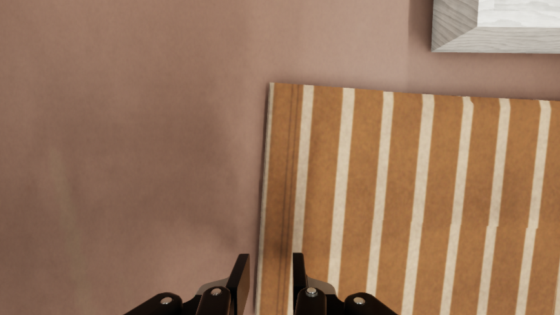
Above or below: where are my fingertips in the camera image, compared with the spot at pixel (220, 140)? below
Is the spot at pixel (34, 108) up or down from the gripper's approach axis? up
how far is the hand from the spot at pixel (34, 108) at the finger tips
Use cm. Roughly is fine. 19
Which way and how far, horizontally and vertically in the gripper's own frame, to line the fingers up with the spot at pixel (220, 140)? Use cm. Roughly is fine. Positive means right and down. (-4, -7)
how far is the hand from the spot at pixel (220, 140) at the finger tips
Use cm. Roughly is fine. 9
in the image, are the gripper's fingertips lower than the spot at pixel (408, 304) no
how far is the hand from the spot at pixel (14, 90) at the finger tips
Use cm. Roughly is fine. 21
